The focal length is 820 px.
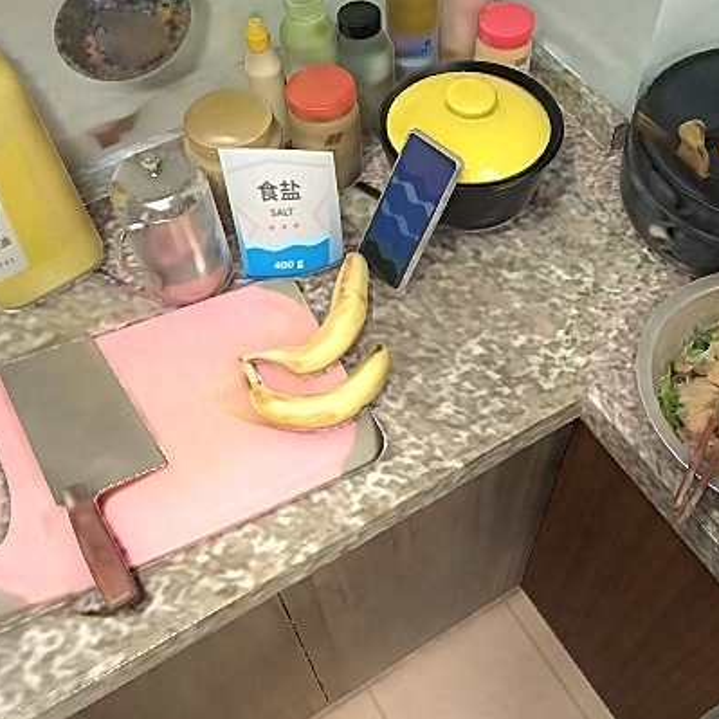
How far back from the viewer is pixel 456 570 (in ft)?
3.984

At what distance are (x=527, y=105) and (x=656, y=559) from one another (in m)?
0.549

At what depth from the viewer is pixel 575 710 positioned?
141.5 cm

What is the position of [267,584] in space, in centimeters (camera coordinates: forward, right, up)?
(77.4, -8.6, -21.4)

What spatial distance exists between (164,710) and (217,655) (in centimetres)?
11.8

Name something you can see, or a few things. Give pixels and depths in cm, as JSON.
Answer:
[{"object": "salt pouch", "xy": [298, 213], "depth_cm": 90.4}, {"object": "hanging ladle", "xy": [96, 29], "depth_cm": 88.4}, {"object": "yellow bananas", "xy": [307, 357], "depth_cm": 85.9}]

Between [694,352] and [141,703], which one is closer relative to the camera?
[694,352]

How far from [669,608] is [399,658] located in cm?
61.1

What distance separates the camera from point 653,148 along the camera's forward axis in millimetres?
875

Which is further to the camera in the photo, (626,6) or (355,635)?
(355,635)

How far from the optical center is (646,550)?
0.949 meters

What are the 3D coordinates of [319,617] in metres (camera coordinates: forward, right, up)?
(1.033, -0.049, -0.327)

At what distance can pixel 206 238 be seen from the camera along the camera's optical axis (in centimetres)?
89.5

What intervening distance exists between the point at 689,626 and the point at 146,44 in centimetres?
90.5

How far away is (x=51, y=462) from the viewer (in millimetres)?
838

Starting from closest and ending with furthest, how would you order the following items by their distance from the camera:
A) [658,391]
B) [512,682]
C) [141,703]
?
[658,391] < [141,703] < [512,682]

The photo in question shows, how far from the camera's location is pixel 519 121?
0.928 meters

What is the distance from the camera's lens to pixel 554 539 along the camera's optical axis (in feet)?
3.958
